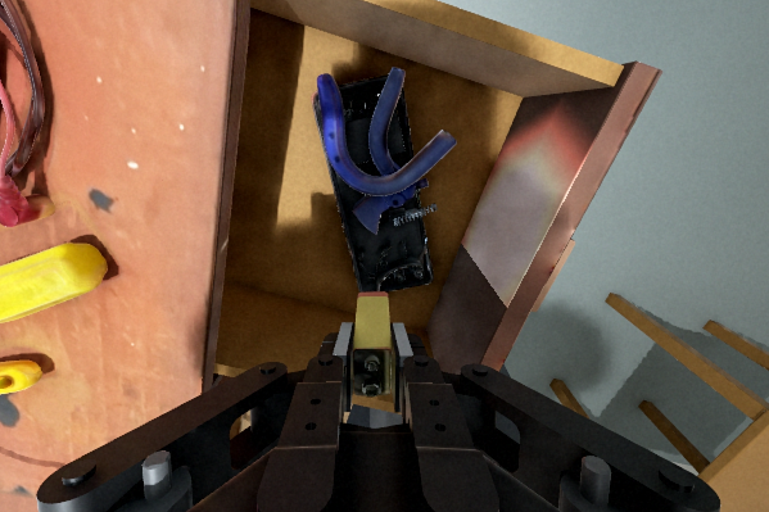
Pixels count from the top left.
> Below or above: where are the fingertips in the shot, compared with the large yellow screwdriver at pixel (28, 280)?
below
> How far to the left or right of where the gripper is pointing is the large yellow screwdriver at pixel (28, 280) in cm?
left 16.6
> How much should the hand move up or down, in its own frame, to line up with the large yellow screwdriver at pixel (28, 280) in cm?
up 3.0
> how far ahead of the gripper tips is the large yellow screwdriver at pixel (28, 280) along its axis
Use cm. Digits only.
0.9
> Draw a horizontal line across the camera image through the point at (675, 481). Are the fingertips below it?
no
